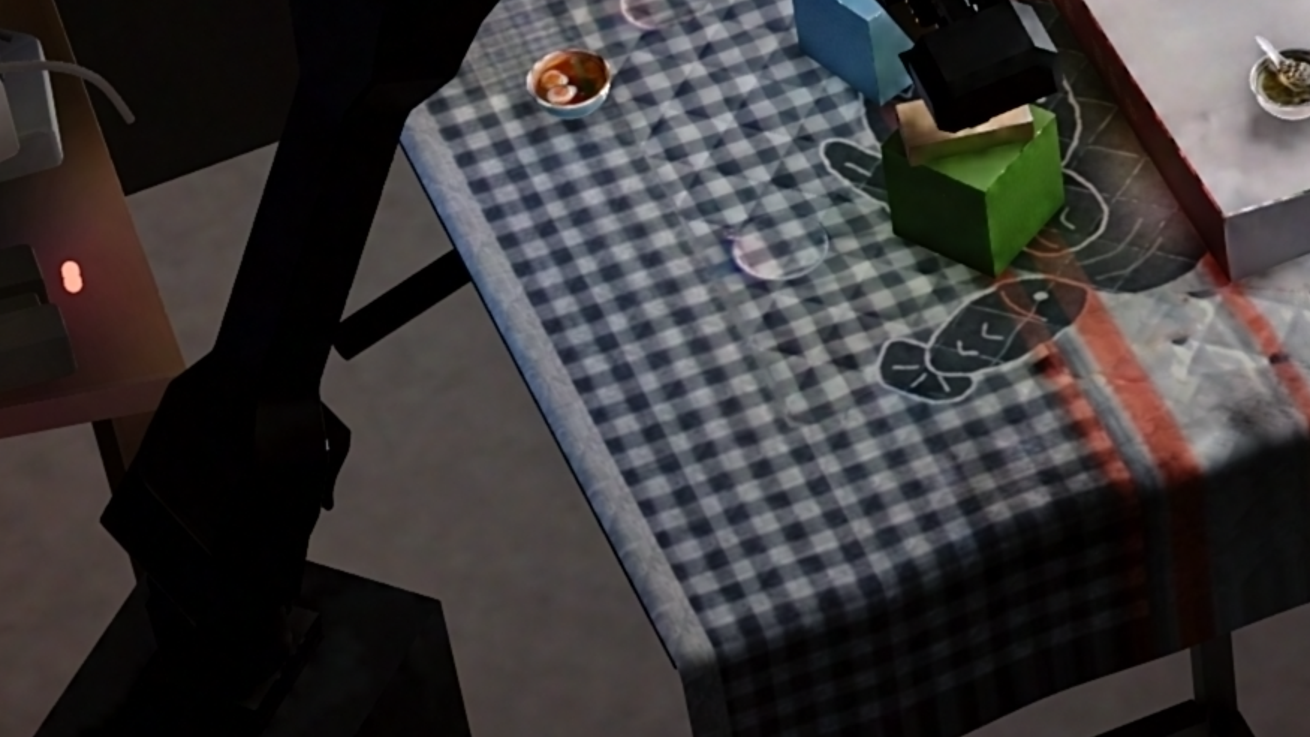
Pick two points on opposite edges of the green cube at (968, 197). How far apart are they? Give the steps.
Physical span ≈ 8.4 cm
Edges: (889, 209), (1062, 183)
Apparent span = √((1062 − 889)² + (209 − 183)²) = 175 px
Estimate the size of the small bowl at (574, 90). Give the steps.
Physical span ≈ 4.1 cm
Edges: (527, 83), (608, 83)
Apparent span = 608 − 527 = 81 px
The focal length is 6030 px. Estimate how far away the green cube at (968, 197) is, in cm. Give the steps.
Depth = focal length × physical span / apparent span = 6030 × 8.4 / 175 = 289.4 cm
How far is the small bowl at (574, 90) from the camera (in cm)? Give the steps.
Depth = focal length × physical span / apparent span = 6030 × 4.1 / 81 = 305.2 cm
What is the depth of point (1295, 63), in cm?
291.8
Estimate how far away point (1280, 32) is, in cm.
296.2
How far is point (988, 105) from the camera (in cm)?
272.1
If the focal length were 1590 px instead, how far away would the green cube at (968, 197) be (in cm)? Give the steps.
Depth = focal length × physical span / apparent span = 1590 × 8.4 / 175 = 76.3 cm
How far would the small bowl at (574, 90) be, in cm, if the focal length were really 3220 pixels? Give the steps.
Depth = focal length × physical span / apparent span = 3220 × 4.1 / 81 = 163.0 cm
